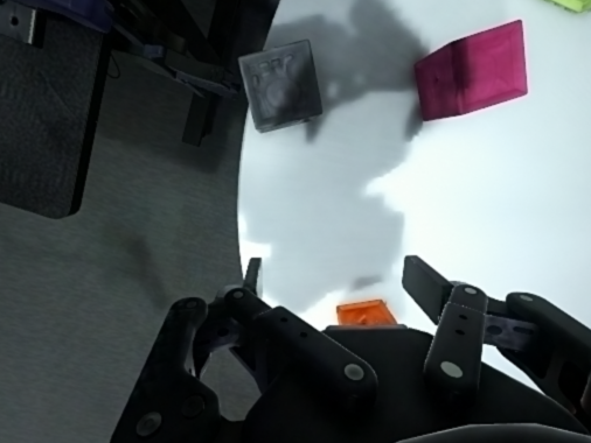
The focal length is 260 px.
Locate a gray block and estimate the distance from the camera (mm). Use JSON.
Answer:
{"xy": [286, 102], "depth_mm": 196}

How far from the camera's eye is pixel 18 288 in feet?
3.467

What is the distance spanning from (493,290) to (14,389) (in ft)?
6.352

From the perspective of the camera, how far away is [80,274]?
105.9 cm

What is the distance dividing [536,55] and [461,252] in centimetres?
20.1

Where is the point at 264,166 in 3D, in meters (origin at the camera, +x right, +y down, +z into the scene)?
(-0.033, -0.058, 0.259)

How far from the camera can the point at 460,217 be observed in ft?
0.955

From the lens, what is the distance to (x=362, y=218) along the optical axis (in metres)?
0.283

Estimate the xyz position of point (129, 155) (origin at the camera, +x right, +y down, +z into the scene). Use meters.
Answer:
(-0.635, -0.255, 0.937)

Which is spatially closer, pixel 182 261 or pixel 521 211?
pixel 521 211

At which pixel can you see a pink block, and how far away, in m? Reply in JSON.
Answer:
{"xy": [482, 70], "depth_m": 0.201}

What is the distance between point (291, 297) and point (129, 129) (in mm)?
965

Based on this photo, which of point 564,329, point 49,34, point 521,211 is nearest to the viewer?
point 564,329

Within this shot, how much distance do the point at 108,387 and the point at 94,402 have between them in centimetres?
12.1

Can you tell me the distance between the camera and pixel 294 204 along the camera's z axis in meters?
0.273

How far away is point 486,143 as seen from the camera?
27.1 centimetres

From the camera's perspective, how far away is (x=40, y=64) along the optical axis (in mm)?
202

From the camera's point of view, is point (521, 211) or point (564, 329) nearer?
point (564, 329)

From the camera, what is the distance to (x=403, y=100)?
0.252 meters
